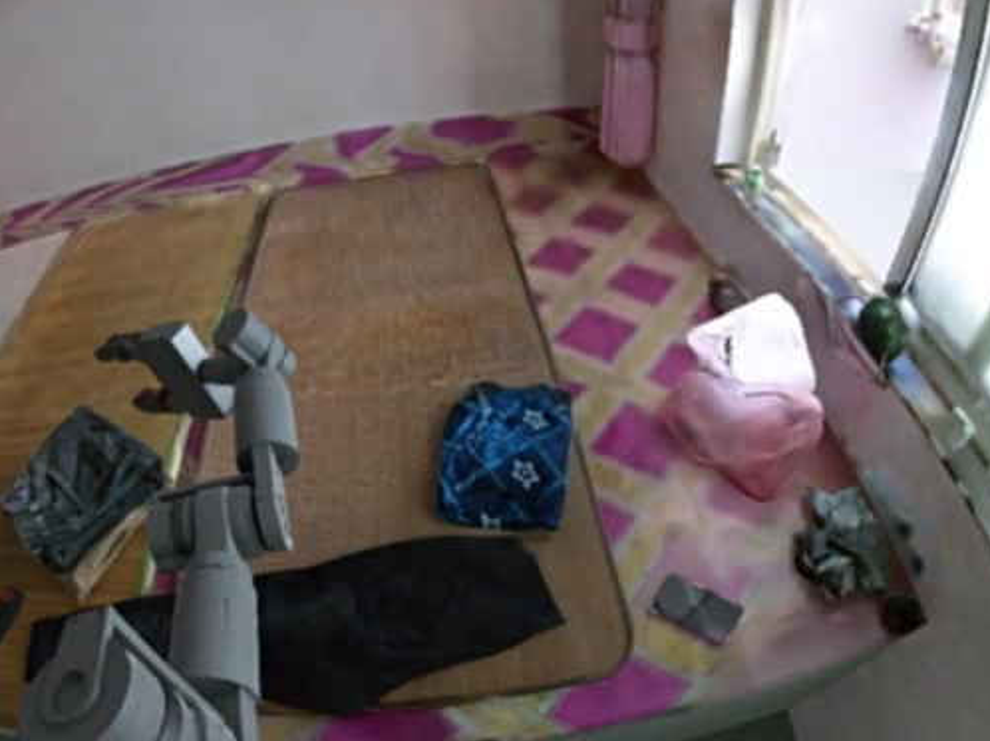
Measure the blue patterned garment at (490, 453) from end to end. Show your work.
True size ≈ 23.7 cm
Endpoints: (441, 448), (568, 463)
Size in pixels = √((568 - 441)² + (463 - 448)²) = 128 px
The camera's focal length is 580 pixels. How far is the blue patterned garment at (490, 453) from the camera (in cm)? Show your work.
Depth = focal length × true size / size in pixels = 580 × 23.7 / 128 = 107.4 cm
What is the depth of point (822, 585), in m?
0.770
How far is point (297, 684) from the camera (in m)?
0.811
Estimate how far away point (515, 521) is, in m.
0.980
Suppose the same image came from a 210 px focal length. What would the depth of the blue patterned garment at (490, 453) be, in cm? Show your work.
Depth = focal length × true size / size in pixels = 210 × 23.7 / 128 = 38.9 cm
